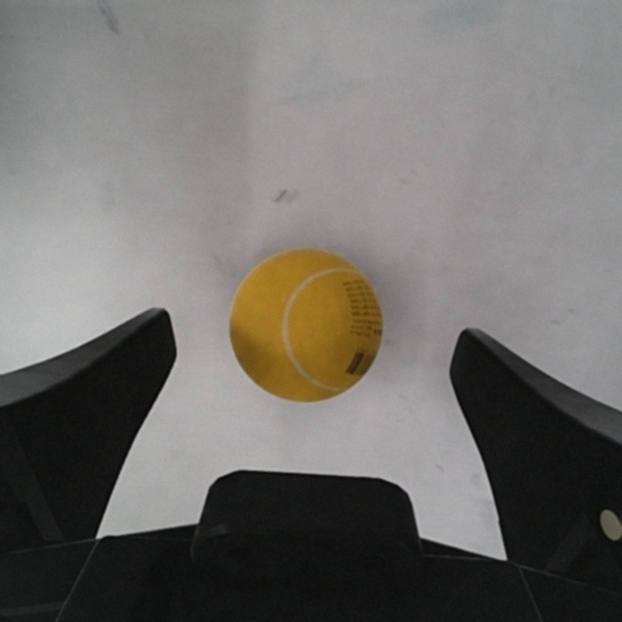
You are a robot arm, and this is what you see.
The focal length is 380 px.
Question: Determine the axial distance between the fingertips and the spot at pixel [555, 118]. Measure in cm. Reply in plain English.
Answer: Projected onto the approach axis, the distance from the fingertips to the spot at pixel [555, 118] comes to 7.5 cm.

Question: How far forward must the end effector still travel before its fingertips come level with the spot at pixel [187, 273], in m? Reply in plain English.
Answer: Along the tool axis, the spot at pixel [187, 273] sits beyond the tool tip by 0.046 m.

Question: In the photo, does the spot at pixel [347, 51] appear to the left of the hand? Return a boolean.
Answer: False

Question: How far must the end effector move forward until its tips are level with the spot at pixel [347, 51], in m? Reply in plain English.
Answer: The spot at pixel [347, 51] lies ahead of the gripper tips, along the gripper axis, by 0.081 m.

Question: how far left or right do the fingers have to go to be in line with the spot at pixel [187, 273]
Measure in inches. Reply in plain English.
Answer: The lateral offset of the spot at pixel [187, 273] from the gripper fingertips is 2.3 in left.

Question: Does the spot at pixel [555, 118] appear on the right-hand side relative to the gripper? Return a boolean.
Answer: True

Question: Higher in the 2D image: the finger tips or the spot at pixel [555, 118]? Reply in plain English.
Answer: In the 2D image, the spot at pixel [555, 118] appears higher than the finger tips.

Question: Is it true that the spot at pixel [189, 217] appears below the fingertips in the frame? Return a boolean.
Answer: False.

